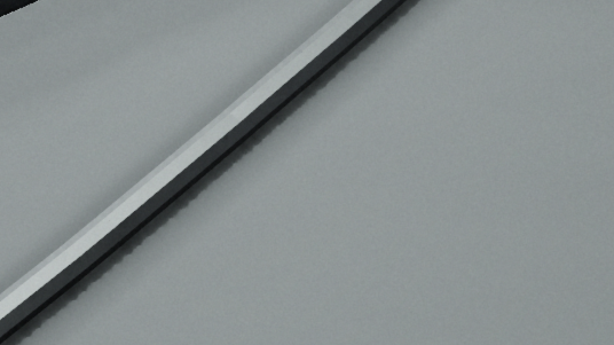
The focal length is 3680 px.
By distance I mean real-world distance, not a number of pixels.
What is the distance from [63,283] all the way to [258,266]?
3.3 centimetres

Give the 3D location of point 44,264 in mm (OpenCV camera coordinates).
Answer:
(-43, 15, 606)

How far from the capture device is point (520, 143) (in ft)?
2.10

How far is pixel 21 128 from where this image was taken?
2.120ft

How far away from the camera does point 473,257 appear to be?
0.62m

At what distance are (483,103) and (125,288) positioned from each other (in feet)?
0.26

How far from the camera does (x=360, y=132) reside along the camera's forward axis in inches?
25.36

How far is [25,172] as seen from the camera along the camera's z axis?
63.6 cm

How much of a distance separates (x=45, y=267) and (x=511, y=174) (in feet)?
0.28

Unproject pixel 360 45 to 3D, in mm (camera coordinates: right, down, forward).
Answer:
(10, -23, 665)

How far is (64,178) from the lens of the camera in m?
0.64

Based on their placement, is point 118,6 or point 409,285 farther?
point 118,6

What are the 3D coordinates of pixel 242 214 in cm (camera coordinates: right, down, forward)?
(-1.1, 0.7, 62.6)

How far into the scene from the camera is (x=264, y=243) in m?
0.62

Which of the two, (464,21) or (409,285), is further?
(464,21)

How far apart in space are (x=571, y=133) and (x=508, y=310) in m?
0.05

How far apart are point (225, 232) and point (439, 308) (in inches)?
1.62

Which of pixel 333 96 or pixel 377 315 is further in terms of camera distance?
pixel 333 96

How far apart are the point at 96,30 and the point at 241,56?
2.8cm

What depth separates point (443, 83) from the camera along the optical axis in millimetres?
655

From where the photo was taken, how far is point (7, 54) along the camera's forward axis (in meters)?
0.66
